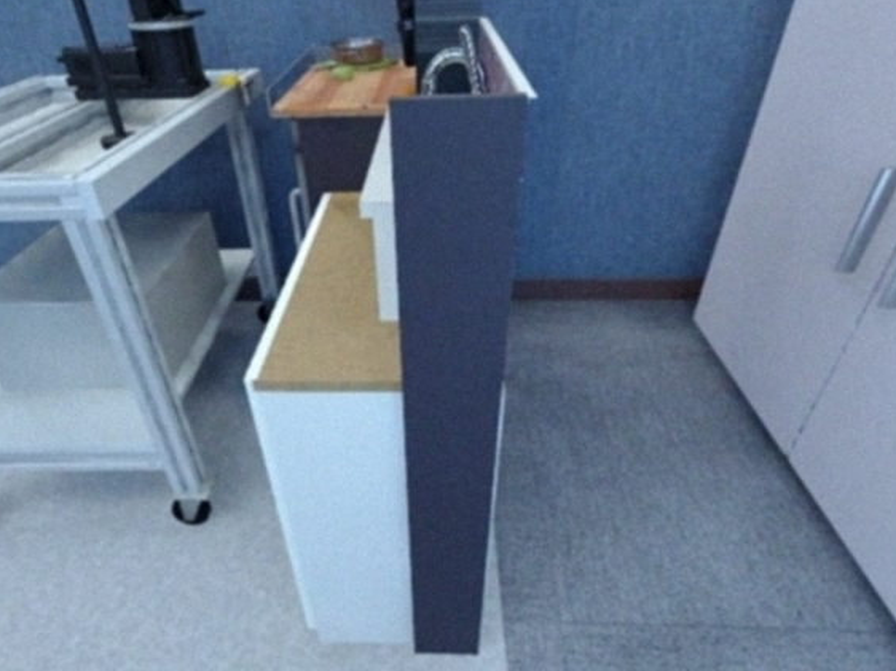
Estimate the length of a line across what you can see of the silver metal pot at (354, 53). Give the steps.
True size ~ 8.8 cm
Opposite edges: (333, 51), (382, 51)
Size in the image = 382 - 333 = 49 px
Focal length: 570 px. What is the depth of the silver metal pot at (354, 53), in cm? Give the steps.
Distance from the camera = focal length * true size / size in the image = 570 * 8.8 / 49 = 102.4 cm
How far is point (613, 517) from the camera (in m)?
0.92
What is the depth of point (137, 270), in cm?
89.7
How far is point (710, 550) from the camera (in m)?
0.87
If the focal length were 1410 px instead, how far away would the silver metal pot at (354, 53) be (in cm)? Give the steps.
Distance from the camera = focal length * true size / size in the image = 1410 * 8.8 / 49 = 253.2 cm
